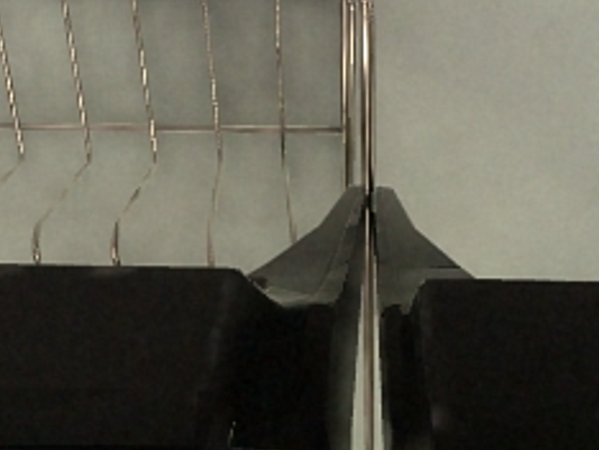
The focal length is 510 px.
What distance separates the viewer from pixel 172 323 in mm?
37

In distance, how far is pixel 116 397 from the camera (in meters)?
0.035

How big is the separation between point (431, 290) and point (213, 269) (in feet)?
0.051

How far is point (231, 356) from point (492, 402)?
17 millimetres

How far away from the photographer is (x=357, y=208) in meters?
0.122

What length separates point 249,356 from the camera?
0.135ft

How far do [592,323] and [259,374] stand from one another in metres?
0.026

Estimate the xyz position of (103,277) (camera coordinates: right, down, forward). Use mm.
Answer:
(-13, 3, 40)

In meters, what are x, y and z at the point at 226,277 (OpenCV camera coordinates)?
(-0.005, 0.003, 0.038)

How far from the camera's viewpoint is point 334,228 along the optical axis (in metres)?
0.109

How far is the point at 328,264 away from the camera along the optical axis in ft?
0.296

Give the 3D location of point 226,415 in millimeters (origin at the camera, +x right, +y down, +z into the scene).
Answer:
(-4, 11, 35)

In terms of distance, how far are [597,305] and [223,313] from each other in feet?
0.082

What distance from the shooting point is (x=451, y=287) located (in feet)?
0.117

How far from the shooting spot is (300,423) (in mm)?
66

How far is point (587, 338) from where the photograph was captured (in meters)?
0.033

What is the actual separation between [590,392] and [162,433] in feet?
0.083
